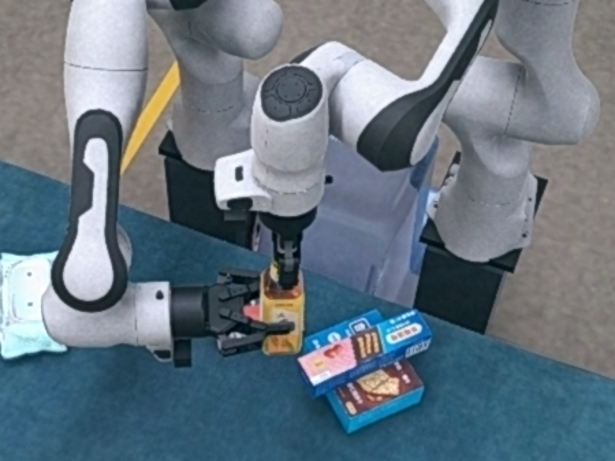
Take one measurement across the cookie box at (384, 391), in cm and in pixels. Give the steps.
Real size ≈ 14.1 cm
Endpoints: (336, 413), (418, 377)
Size in the image = √((418 - 336)² + (413 - 377)²) = 90 px
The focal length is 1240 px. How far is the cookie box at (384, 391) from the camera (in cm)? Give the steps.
Depth = focal length · real size / size in the image = 1240 · 14.1 / 90 = 194.3 cm
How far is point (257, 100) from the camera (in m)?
1.36
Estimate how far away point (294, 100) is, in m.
1.34
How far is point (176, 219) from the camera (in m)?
2.41
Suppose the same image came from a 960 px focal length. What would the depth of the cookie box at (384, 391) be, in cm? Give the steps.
Depth = focal length · real size / size in the image = 960 · 14.1 / 90 = 150.4 cm
